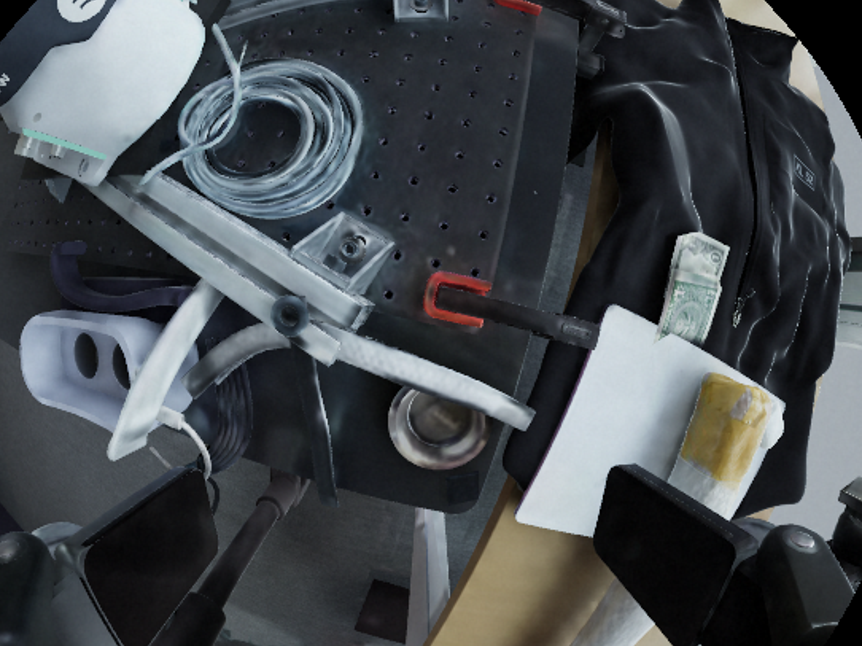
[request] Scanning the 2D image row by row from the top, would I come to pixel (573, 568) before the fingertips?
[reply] no
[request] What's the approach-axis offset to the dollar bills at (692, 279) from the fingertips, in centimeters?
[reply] 14.6
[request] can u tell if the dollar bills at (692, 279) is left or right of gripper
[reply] right
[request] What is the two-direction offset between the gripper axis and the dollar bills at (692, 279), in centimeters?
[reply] 23.9 to the right; 8.5 up
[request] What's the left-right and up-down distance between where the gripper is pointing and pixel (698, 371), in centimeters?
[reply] 26.3 to the right; 0.7 up
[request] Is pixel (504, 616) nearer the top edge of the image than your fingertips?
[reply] no
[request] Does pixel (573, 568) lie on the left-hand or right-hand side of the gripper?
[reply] right
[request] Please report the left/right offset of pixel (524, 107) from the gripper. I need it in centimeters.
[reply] 8.3 to the right
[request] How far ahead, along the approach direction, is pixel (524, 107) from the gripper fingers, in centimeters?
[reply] 12.9
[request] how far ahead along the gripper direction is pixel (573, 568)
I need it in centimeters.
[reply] 20.9
